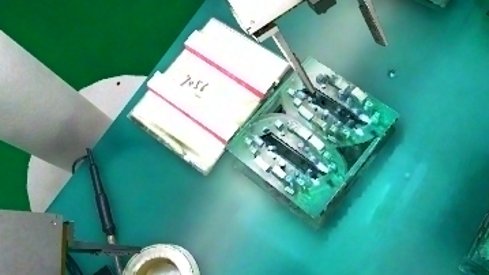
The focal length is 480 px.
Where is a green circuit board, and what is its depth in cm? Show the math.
Location: (316, 144)
Edges: (270, 183), (351, 83)
Apparent size = √((351 − 270)² + (183 − 83)²) = 129 px
Physical size ≈ 17.1 cm
Distance = focal length × physical size / apparent size = 480 × 17.1 / 129 = 63.6 cm
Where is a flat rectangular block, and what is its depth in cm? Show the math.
Location: (200, 116)
Edges: (166, 146), (249, 36)
Apparent size = √((249 − 166)² + (146 − 36)²) = 138 px
Physical size ≈ 21.0 cm
Distance = focal length × physical size / apparent size = 480 × 21.0 / 138 = 73.0 cm
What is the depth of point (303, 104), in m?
0.65
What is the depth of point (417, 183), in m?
0.63
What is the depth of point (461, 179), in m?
0.62
